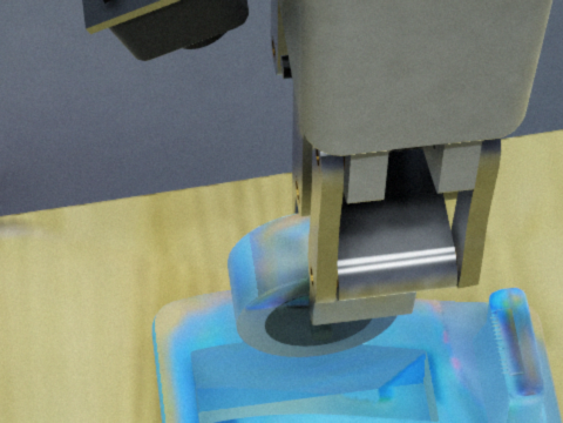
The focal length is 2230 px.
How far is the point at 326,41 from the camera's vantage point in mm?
359

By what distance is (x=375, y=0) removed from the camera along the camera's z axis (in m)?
0.349

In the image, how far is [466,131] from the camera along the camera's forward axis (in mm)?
387

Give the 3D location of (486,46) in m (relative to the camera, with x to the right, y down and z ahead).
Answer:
(0.034, -0.027, 0.365)

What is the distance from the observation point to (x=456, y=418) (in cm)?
57.1

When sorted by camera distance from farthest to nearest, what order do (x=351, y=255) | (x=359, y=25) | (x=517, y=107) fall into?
(x=351, y=255) → (x=517, y=107) → (x=359, y=25)

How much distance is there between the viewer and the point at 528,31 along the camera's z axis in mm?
363

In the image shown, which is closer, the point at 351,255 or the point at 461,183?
the point at 461,183

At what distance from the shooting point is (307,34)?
14.25 inches

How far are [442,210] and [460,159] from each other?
0.045 m

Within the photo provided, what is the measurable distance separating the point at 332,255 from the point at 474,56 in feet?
0.238

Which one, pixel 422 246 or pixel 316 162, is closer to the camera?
pixel 316 162

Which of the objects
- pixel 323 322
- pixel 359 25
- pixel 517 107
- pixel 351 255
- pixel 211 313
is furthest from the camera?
pixel 211 313

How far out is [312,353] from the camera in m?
0.533

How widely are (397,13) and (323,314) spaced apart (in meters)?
0.159

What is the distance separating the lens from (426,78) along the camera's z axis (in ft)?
1.215

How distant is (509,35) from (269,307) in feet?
0.530

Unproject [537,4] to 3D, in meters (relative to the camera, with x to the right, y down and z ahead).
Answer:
(0.041, -0.033, 0.357)

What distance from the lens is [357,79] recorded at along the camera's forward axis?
0.368m

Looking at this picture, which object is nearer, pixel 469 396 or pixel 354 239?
pixel 354 239

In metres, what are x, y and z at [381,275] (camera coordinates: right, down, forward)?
(0.020, 0.013, 0.438)

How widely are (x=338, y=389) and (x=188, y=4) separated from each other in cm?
21.0

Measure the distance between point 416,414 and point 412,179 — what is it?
0.156m
